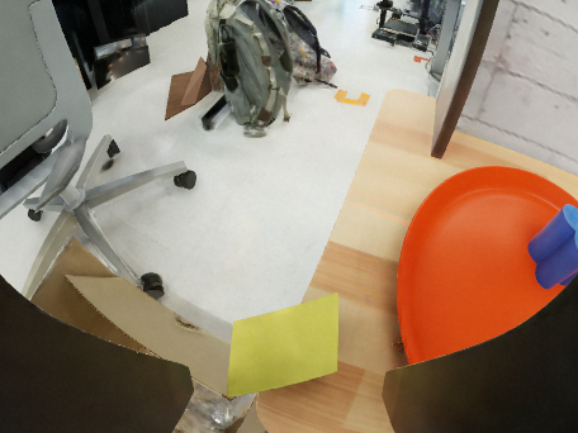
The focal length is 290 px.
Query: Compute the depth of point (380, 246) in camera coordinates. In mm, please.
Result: The camera's distance to point (380, 246) comes out to 157 millimetres.
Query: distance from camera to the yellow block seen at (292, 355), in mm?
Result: Along the camera's viewing axis, the yellow block seen at (292, 355) is 91 millimetres out.
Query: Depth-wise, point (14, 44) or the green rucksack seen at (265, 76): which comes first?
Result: Between point (14, 44) and the green rucksack seen at (265, 76), the one more in the foreground is point (14, 44).
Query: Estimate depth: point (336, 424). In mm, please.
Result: The z-distance from the camera to point (336, 424) is 107 millimetres.
